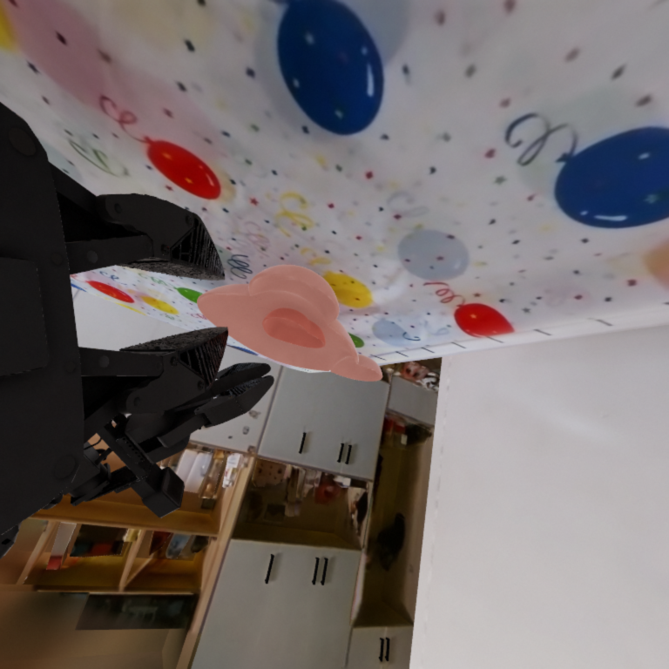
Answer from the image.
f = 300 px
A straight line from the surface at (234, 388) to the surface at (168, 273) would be 24.5 centimeters long.
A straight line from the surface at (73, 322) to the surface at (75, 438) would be 2.7 centimeters long.
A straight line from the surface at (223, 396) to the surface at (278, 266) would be 22.4 centimeters long.
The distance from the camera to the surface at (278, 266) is 20.4 centimeters.
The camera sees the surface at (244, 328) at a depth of 35.6 centimeters.
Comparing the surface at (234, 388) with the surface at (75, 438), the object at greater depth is the surface at (234, 388).
